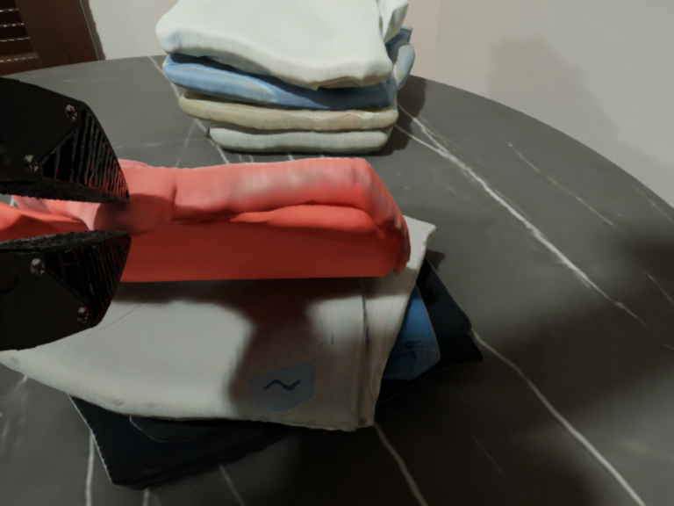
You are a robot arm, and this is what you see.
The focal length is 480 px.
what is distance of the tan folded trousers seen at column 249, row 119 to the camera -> about 58.4 cm
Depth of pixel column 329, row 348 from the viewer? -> about 30.2 cm
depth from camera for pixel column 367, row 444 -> about 33.2 cm
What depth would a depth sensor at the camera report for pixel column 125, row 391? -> about 26.8 cm
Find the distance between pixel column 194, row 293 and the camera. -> about 33.6 cm
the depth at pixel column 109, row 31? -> about 100.9 cm
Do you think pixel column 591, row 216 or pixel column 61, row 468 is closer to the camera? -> pixel column 61, row 468
